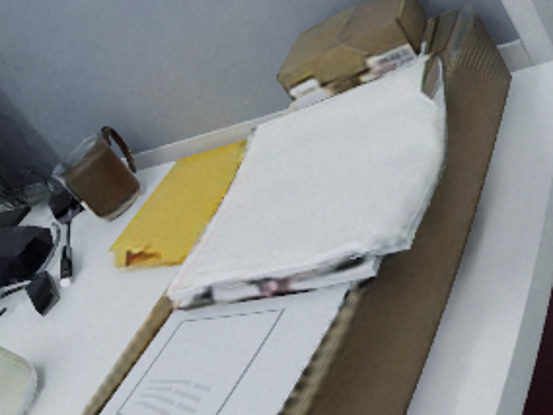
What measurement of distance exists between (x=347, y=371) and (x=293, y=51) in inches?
13.29

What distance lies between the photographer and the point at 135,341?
420 millimetres

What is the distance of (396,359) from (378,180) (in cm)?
10.5

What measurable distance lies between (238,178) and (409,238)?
0.220 meters

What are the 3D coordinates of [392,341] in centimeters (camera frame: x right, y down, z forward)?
(6.5, 7.7, 34.2)

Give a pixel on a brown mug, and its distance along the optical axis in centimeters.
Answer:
(88, 166), 85.5 centimeters

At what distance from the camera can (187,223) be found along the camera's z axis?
72.1 centimetres

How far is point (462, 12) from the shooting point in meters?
0.491

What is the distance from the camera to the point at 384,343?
1.104 feet

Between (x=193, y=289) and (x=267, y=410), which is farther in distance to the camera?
(x=193, y=289)

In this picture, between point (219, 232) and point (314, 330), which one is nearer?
point (314, 330)

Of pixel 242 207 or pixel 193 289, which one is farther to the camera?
pixel 242 207

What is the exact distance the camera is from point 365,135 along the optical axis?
0.418m

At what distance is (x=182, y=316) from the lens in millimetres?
406

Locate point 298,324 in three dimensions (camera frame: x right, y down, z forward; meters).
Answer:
(0.012, 0.063, 0.328)

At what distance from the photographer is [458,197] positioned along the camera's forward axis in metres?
0.418

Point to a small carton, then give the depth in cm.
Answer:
(345, 37), 49.9 cm

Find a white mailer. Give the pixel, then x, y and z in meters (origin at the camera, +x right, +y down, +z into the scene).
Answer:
[335,174], at (0.039, -0.021, 0.400)

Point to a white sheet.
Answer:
(232, 384)

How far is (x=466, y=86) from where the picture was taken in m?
0.453

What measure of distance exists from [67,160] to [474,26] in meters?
0.666
